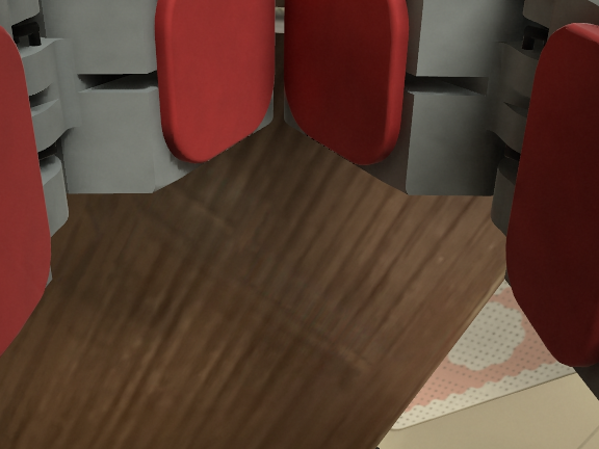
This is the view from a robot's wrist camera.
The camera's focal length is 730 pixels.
The spot at (267, 11) lies at roughly one hundred twenty-two millimetres from the camera.
From the spot at (431, 149) to the spot at (267, 11) it is thirty-eight millimetres.
Between the spot at (593, 347) and the spot at (431, 149), the one closer to the camera is the spot at (593, 347).
Looking through the camera, the spot at (15, 96) is about seventy-one millimetres away.
The range from the camera to the spot at (348, 48) is one hundred ten millimetres.
The range from the camera to the spot at (493, 52) is one hundred millimetres.
The camera sees the spot at (535, 208) at a depth of seventy-six millimetres.
Straight-line distance, the spot at (15, 96) to the spot at (593, 347): sixty millimetres.
